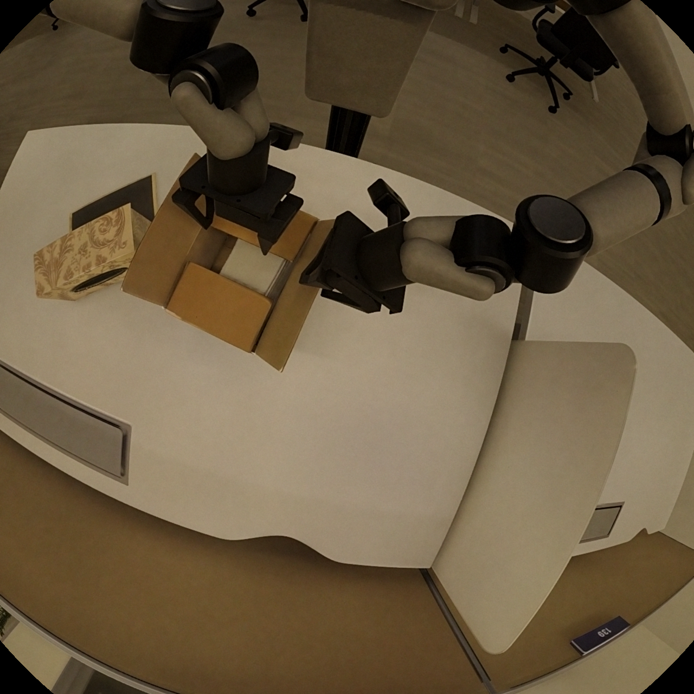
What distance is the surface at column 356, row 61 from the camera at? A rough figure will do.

34 centimetres, roughly.

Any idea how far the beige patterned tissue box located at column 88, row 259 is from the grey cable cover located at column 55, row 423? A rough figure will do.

39 centimetres or so.

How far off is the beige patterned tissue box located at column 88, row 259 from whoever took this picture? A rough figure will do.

Maybe 36 centimetres.

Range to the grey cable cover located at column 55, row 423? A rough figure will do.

About 46 centimetres from the camera.

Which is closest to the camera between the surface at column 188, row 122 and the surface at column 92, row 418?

That's the surface at column 188, row 122.

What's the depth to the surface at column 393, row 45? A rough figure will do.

Close to 29 centimetres.

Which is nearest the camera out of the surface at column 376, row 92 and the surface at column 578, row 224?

I'd say the surface at column 578, row 224.

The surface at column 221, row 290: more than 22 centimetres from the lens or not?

Yes

